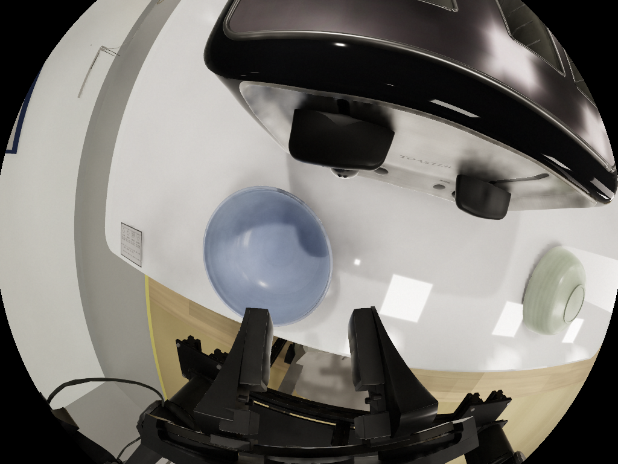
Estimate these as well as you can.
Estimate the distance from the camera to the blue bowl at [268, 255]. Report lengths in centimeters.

24.3 cm.

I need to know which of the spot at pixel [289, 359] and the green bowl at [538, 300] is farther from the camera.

The spot at pixel [289, 359].

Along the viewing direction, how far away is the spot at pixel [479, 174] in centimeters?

11.2 cm.

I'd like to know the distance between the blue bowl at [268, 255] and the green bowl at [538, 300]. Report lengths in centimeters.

34.9 cm.

